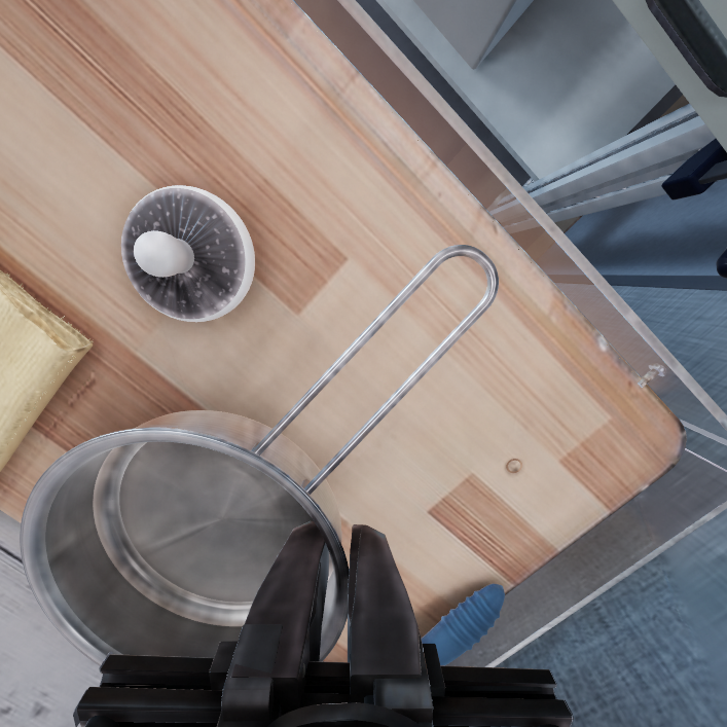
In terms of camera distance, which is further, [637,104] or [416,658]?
[637,104]

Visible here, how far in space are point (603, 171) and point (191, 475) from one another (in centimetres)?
36.1

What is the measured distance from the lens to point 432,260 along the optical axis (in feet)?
0.267

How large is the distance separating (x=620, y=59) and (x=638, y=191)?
25.8 cm

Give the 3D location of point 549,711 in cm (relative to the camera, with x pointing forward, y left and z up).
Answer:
(7.2, -3.7, -7.0)

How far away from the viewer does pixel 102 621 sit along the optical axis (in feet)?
0.392

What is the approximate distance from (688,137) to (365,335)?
0.885ft

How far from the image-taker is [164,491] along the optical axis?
13.0 cm

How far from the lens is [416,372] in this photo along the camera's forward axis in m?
0.088

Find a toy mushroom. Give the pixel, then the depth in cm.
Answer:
(179,254), 10.9 cm

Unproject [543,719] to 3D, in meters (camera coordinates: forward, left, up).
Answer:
(0.071, -0.036, -0.071)

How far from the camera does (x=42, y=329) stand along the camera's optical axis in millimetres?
141

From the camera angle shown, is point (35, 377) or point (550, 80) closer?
point (35, 377)

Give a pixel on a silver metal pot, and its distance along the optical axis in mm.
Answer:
(202, 512), 132 mm

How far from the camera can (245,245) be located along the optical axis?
125mm

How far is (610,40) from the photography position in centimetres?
42.1

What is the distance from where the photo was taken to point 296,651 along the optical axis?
2.85 inches

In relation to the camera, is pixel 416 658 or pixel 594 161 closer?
pixel 416 658

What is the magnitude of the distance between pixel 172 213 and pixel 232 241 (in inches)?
0.82
